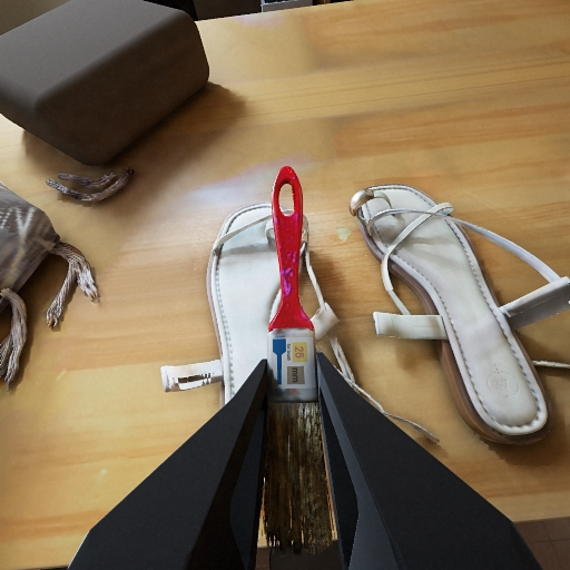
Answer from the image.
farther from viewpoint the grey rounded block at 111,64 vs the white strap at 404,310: The grey rounded block.
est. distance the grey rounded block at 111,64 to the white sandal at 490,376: 0.491 meters.
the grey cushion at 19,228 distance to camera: 0.236 meters.
